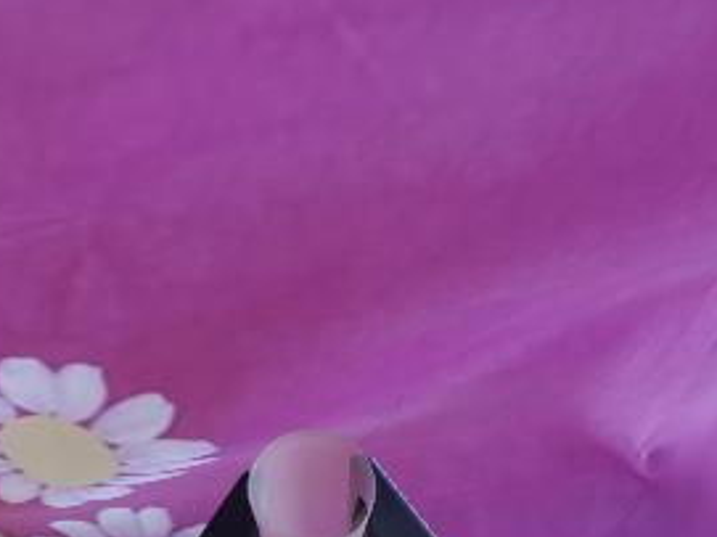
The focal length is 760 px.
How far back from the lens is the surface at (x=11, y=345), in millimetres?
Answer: 308 mm.
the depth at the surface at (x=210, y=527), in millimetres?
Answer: 87 mm.
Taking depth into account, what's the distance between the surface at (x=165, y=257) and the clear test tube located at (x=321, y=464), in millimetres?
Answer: 199 mm.
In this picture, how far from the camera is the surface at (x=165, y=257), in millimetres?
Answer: 276 mm.
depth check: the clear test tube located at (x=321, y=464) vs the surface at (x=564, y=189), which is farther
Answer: The surface at (x=564, y=189).
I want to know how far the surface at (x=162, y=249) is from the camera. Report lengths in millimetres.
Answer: 272 mm.
